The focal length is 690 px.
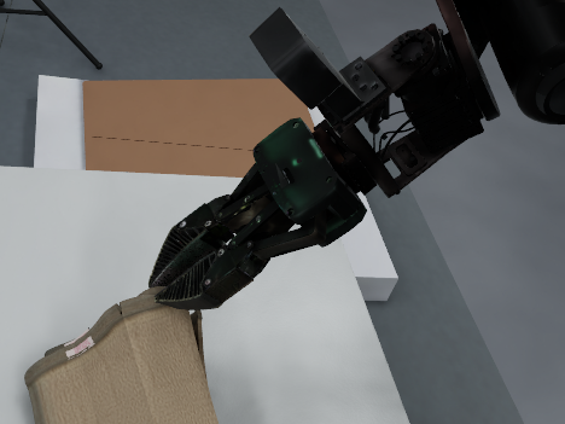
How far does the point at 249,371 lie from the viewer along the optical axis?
618mm

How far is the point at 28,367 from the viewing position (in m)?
0.570

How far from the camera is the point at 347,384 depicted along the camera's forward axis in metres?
0.633

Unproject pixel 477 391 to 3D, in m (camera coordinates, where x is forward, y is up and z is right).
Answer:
(1.643, -0.437, 0.474)

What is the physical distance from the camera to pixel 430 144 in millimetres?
520

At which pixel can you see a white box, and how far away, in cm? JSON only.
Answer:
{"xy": [64, 93], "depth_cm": 196.2}

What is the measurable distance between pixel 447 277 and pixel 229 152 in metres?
0.699

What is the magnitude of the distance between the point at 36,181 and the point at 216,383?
11.64 inches

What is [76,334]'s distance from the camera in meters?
0.605

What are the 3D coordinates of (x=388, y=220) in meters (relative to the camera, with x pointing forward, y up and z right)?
(2.033, -0.025, 0.313)

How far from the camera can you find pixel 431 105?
19.05 inches

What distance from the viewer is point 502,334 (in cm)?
180.2

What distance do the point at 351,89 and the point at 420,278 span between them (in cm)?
149.6

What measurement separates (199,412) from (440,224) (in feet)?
5.465

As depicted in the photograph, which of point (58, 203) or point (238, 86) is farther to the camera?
point (238, 86)

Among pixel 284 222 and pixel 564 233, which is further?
pixel 564 233

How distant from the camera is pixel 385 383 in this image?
64.5 centimetres
